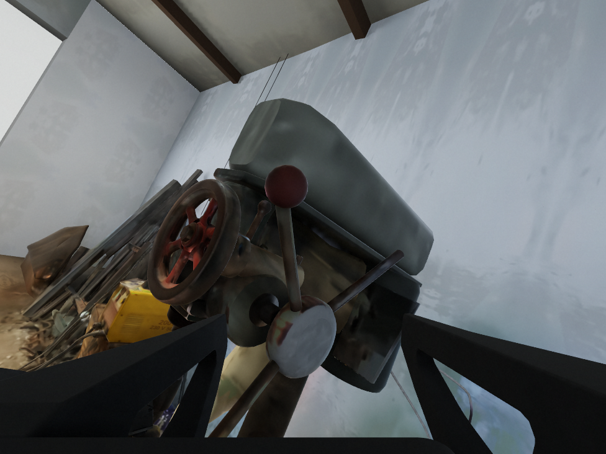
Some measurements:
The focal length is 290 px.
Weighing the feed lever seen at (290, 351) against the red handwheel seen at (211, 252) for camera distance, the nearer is the red handwheel.
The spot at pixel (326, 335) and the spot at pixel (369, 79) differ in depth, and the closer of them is the spot at pixel (326, 335).
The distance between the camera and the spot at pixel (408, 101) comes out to 1290 millimeters.
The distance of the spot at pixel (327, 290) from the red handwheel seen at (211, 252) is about 346 millimeters.
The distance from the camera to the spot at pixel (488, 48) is 1127 millimeters.
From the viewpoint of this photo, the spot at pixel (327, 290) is 564 millimeters away.
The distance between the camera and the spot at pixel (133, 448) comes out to 33 millimeters.
